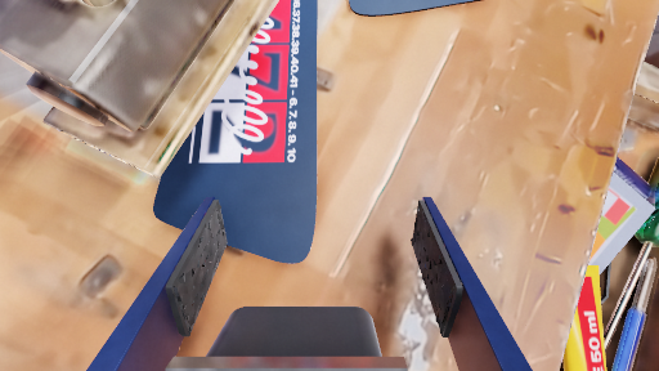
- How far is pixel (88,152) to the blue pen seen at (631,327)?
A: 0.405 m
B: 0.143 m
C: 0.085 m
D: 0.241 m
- A
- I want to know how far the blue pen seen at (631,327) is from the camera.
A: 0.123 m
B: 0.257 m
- B
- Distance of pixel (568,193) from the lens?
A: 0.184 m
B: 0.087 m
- A
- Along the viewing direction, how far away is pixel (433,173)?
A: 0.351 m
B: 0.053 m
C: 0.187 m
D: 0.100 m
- C
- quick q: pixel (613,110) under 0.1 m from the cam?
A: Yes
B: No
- B
